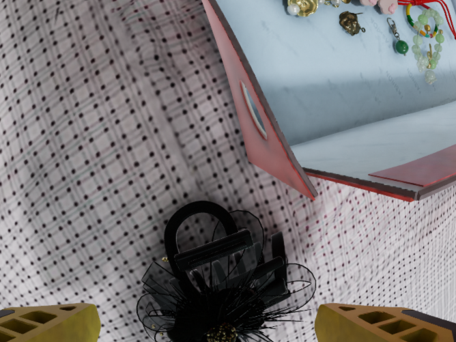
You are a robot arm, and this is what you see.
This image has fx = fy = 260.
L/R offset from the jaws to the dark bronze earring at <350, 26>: 80mm right.
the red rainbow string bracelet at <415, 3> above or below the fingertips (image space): Above.
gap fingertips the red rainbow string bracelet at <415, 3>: 246mm.
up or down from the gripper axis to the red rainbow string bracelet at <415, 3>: Up.
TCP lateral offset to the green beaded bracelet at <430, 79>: 165mm right.
